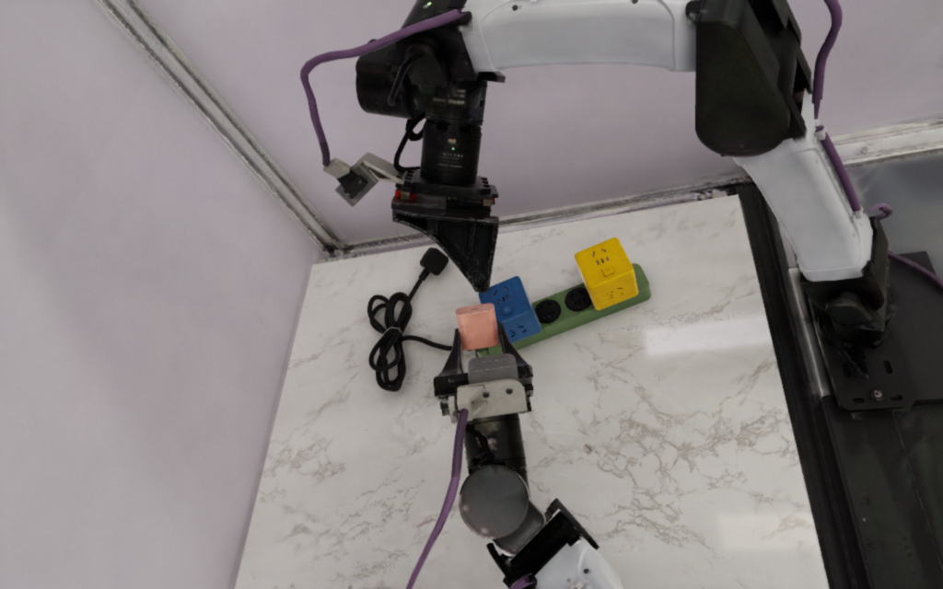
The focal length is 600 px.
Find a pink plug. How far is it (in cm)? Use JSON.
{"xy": [473, 329], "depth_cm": 64.9}
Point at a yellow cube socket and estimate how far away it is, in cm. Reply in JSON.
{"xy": [599, 260], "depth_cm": 75.7}
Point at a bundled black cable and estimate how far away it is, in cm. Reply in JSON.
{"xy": [429, 260], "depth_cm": 92.9}
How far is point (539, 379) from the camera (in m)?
0.800
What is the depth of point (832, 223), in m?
0.520
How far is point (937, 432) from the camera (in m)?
0.616
